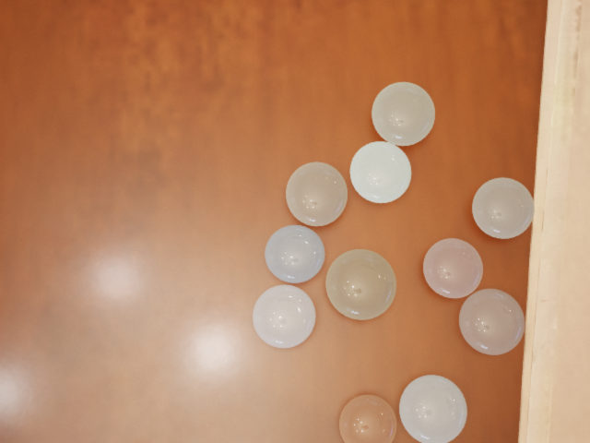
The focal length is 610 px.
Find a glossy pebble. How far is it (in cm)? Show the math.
Pixel: (296, 321)
Opposite edges: (261, 339), (306, 294)
Span in pixels = √((306 - 261)² + (339 - 294)²) = 64 px
Actual span ≈ 1.9 cm
Distance from the camera = focal length · actual span / span in pixels = 610 · 1.9 / 64 = 18.1 cm
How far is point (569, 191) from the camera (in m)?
0.192
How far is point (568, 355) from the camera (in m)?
0.183
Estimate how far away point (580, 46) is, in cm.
20.2
